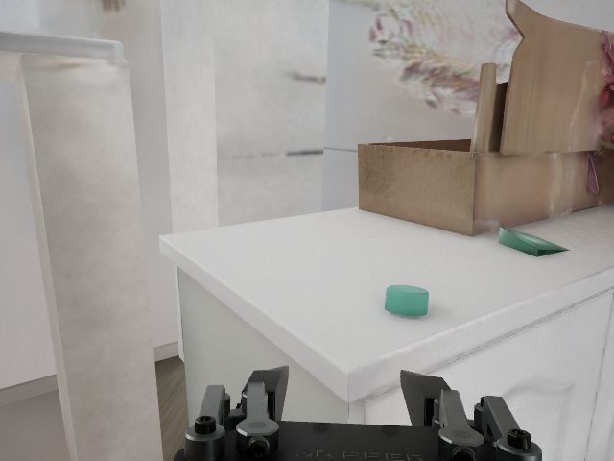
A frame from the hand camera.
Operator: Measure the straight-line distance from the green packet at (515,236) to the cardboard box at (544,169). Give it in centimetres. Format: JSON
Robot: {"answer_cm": 19.4}
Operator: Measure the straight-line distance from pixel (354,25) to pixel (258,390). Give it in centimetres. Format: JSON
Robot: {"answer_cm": 204.6}
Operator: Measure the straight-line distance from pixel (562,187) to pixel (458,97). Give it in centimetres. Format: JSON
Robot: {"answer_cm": 95.3}
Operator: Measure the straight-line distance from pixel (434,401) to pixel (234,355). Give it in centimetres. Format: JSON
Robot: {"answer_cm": 37.7}
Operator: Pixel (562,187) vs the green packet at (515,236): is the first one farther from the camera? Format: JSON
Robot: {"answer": true}
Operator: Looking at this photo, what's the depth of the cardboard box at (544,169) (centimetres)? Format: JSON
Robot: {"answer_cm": 68.0}
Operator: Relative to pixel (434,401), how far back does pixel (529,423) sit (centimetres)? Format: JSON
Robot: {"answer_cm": 31.0}
